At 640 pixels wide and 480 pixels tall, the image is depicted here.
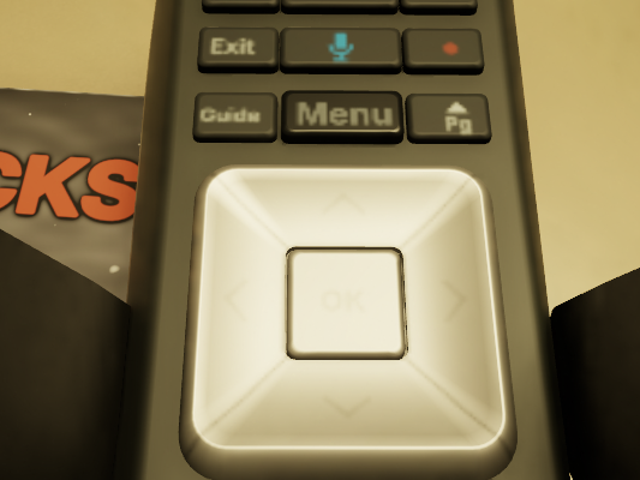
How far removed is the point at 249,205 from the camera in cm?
9.9

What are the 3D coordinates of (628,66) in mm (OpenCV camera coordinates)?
(73, -41, 206)

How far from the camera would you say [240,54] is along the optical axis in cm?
10.8

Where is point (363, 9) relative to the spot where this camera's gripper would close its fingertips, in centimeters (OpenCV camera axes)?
(0.4, -4.2, 1.0)

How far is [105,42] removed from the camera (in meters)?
0.207

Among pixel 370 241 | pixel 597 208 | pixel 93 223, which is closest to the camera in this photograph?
pixel 370 241

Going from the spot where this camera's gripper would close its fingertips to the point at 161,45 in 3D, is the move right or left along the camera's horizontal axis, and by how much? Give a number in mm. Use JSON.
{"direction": "left", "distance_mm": 22}

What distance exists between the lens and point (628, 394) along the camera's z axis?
77 millimetres

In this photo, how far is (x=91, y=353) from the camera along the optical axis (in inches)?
3.18

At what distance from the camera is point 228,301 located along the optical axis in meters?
0.093

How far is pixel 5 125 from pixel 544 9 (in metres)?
0.130

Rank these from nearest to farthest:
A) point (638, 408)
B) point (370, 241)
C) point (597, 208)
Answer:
point (638, 408)
point (370, 241)
point (597, 208)

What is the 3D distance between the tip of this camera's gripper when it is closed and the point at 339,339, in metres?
0.009

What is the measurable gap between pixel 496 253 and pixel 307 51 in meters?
0.035

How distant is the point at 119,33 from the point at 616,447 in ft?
0.538

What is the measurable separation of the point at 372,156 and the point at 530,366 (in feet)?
0.099

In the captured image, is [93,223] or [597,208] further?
[597,208]

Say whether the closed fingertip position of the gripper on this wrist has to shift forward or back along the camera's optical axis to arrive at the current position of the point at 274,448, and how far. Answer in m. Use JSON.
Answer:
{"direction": "back", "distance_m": 0.017}

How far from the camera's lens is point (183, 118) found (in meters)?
0.105

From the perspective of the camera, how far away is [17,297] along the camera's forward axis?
6.2 cm

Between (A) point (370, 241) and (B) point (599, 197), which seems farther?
(B) point (599, 197)

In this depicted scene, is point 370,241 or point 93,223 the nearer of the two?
point 370,241

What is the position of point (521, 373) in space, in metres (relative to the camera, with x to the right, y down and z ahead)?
(0.021, 0.014, 0.091)

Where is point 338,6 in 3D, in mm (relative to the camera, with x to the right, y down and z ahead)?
(2, -30, 112)

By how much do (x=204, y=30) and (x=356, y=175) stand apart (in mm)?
28

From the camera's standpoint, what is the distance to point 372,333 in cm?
9.3
